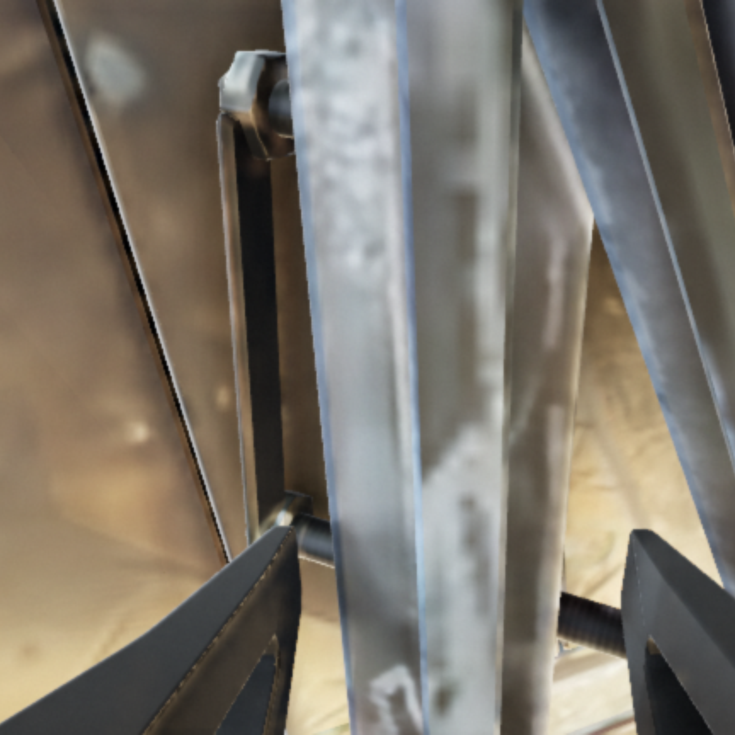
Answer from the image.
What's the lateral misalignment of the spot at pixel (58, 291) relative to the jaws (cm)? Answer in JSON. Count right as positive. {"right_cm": -5.9}
